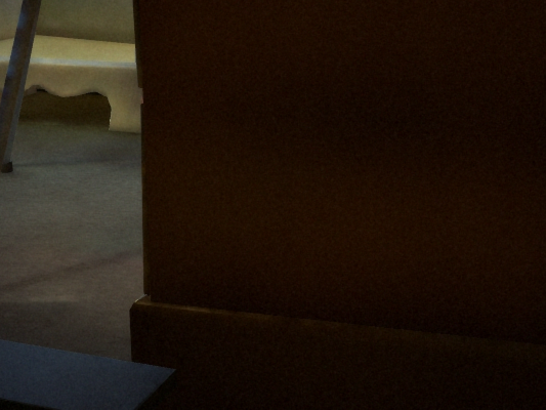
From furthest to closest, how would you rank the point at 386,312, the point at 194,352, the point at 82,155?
the point at 82,155
the point at 194,352
the point at 386,312

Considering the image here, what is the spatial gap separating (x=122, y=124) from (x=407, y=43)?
117.9cm

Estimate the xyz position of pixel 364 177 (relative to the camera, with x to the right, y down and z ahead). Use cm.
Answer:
(6.2, -1.8, 61.4)

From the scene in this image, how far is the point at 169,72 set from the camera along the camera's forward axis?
0.631 m

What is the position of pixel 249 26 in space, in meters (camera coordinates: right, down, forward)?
(-0.016, -0.119, 0.606)

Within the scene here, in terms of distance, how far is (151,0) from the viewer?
2.034 feet

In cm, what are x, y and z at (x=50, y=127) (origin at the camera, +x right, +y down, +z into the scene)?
(-42.5, -14.8, 174.4)

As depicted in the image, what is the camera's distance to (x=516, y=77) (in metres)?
0.568

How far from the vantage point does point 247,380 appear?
2.224 feet

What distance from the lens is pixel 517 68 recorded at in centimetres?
56.6

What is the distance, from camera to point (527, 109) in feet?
1.875

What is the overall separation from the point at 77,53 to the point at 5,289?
0.941 metres

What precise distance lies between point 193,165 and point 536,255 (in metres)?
0.243

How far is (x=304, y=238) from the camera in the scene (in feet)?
2.096

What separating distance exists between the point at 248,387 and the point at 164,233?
13.2 centimetres

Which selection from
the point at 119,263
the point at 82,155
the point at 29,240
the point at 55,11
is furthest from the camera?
the point at 55,11

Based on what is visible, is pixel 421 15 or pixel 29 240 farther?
pixel 29 240

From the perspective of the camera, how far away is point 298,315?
657 millimetres

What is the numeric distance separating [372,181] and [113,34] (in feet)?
4.917

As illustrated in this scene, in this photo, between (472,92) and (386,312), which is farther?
(386,312)

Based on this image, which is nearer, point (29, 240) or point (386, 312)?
point (386, 312)

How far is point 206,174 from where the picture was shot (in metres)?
0.646

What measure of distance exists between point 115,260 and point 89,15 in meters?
1.094
